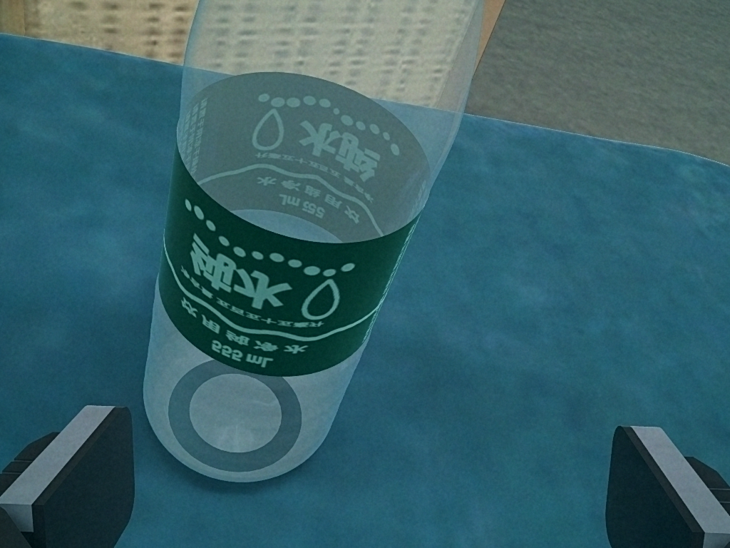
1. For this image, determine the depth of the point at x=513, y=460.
Approximately 29.8 centimeters
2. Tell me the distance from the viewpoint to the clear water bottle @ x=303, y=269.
Approximately 18.4 centimeters
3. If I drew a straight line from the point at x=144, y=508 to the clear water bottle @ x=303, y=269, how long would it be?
Approximately 11.2 centimeters
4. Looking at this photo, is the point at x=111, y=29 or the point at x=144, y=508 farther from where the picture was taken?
The point at x=111, y=29
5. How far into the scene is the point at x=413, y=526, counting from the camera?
Approximately 27.0 centimeters
